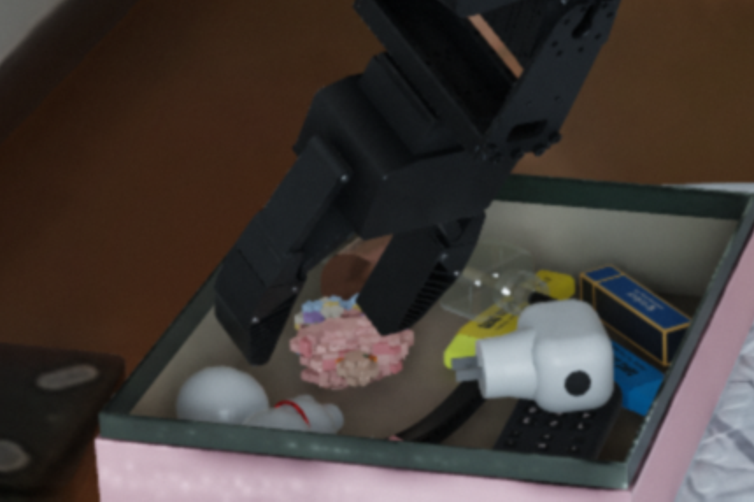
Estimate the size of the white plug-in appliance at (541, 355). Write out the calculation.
Physical size ≈ 6.4 cm
Edge pixels: (475, 355), (613, 355)
Size in pixels = 613 − 475 = 138 px
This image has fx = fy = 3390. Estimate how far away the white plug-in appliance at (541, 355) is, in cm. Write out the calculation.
Depth = focal length × physical size / size in pixels = 3390 × 6.4 / 138 = 157.2 cm
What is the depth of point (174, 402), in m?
1.56
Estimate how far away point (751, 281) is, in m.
1.65
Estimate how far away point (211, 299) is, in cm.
159.9
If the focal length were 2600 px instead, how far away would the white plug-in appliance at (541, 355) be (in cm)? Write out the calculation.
Depth = focal length × physical size / size in pixels = 2600 × 6.4 / 138 = 120.6 cm
